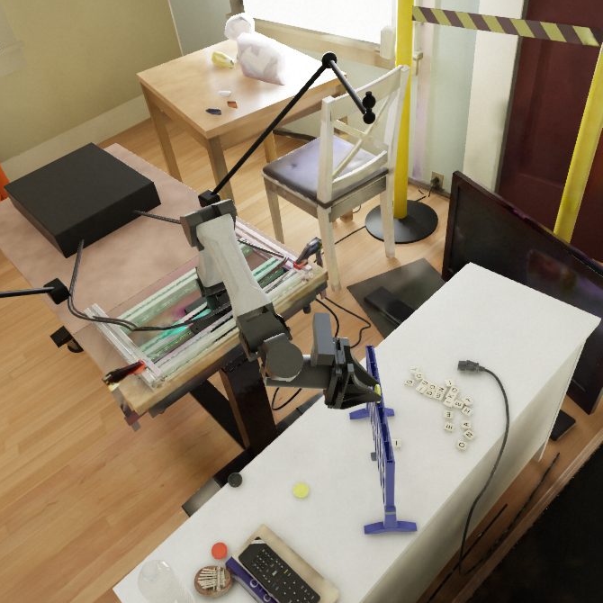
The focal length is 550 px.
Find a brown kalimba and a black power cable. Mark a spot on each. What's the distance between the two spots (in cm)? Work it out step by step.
Brown kalimba: at (218, 580), depth ≈ 102.8 cm
Black power cable: at (469, 364), depth ≈ 127.8 cm
Difference across the image ≈ 68.2 cm
Depth difference = 127.8 − 102.8 = 25.0 cm
Straight-line distance = √(difference across the image² + depth difference²) = √(68.2² + 25.0²) = 72.6 cm
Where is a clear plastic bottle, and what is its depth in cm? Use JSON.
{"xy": [165, 593], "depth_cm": 89.8}
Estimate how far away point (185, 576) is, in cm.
106.9
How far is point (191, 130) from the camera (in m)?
2.309
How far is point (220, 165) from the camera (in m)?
2.240
